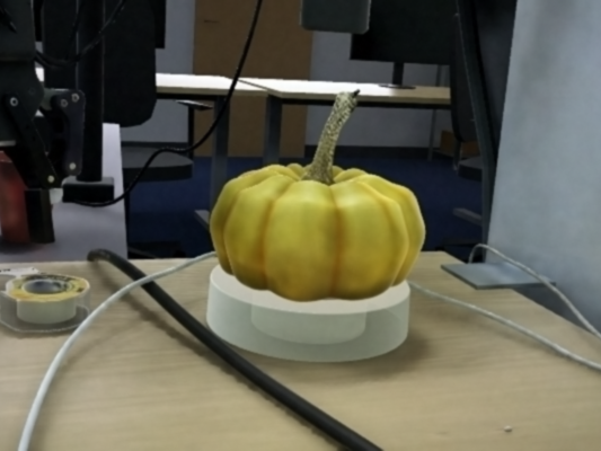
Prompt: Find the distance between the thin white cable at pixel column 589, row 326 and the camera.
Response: 53.7 centimetres.

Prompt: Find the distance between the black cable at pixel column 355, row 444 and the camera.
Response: 36.8 centimetres.

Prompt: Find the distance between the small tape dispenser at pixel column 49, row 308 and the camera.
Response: 48.4 centimetres.

